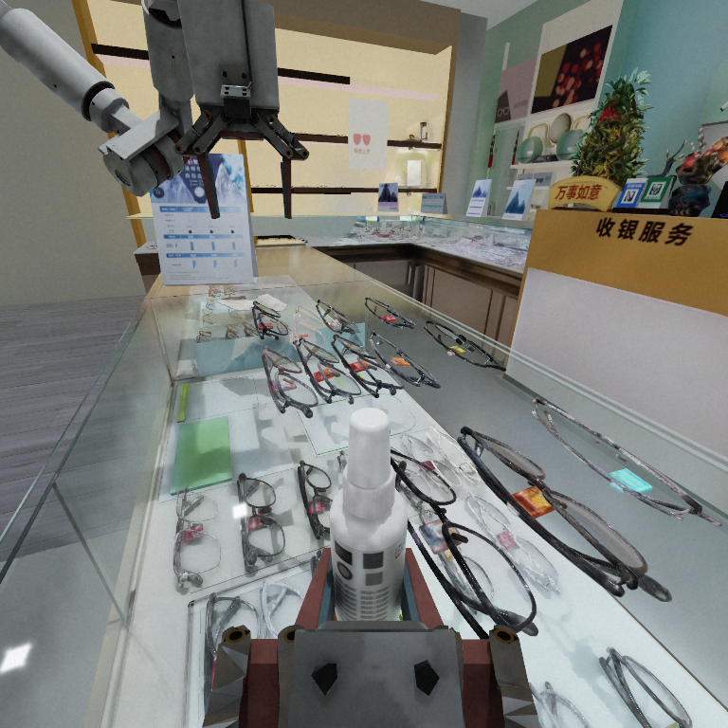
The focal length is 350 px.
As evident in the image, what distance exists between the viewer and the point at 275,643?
0.372ft

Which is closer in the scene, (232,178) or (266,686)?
(266,686)

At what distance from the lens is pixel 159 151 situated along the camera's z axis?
0.522m

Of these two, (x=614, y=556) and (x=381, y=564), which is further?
(x=614, y=556)

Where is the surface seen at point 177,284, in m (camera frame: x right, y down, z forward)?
(-0.443, -0.188, 0.820)

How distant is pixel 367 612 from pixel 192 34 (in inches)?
18.90

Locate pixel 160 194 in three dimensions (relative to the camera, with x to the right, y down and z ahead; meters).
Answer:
(-0.454, -0.378, 0.771)

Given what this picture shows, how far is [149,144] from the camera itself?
50.1 centimetres

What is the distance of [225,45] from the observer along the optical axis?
1.093ft

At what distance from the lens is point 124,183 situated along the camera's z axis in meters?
0.530

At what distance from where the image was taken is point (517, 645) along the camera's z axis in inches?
4.21

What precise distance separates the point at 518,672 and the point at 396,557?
0.052 metres

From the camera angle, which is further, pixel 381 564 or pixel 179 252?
pixel 179 252

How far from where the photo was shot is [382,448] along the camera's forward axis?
0.122 m

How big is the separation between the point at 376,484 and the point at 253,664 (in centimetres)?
6.5

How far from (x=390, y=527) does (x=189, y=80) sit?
24.13 inches

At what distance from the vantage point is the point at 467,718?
0.105 m
